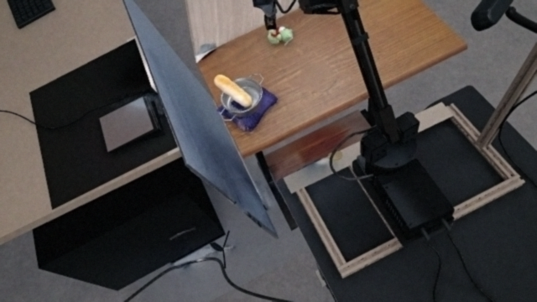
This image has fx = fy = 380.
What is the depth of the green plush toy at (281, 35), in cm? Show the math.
True span ≈ 6.5 cm
Edges: (268, 33), (292, 38)
Span in pixels = √((292 − 268)² + (38 − 33)²) = 25 px
Depth = focal length × true span ÷ span in pixels = 380 × 6.5 ÷ 25 = 98.8 cm
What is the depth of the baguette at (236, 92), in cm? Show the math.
True span ≈ 10.3 cm
Edges: (215, 77), (251, 103)
Span in pixels = √((251 − 215)² + (103 − 77)²) = 44 px
Depth = focal length × true span ÷ span in pixels = 380 × 10.3 ÷ 44 = 89.0 cm
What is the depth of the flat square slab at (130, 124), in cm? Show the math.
True span ≈ 14.1 cm
Edges: (103, 134), (158, 114)
Span in pixels = √((158 − 103)² + (134 − 114)²) = 59 px
Depth = focal length × true span ÷ span in pixels = 380 × 14.1 ÷ 59 = 90.8 cm
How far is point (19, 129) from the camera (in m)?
1.014
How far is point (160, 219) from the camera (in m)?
1.207
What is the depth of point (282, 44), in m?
1.005
